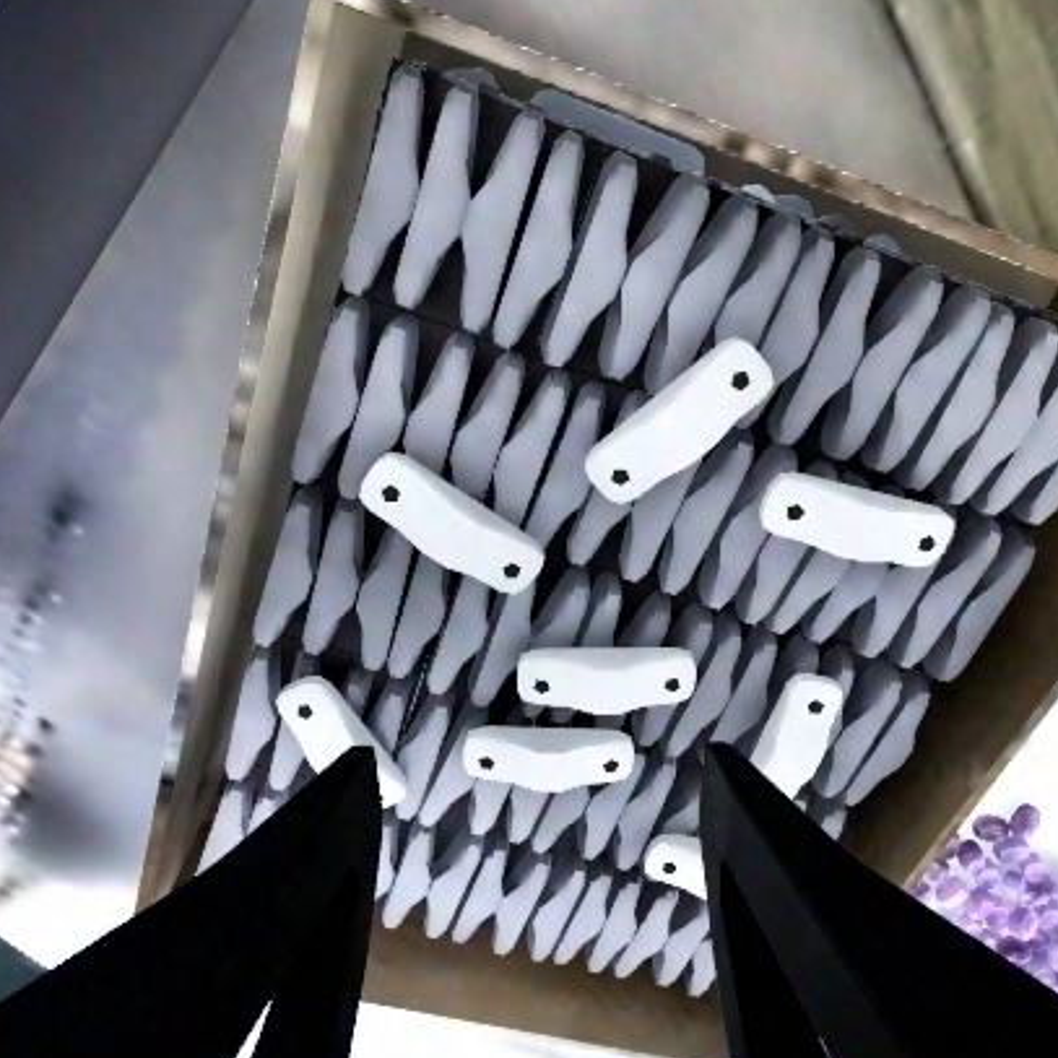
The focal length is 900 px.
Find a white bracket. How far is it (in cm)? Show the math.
Pixel: (562, 687)
Endpoints: (517, 681), (696, 681)
Size in the image = 696 − 517 = 179 px
Physical size ≈ 2.9 cm
Distance = focal length × physical size ÷ size in the image = 900 × 2.9 ÷ 179 = 14.6 cm
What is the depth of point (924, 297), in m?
0.122
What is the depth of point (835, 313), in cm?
12.2
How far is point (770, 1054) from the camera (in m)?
0.094
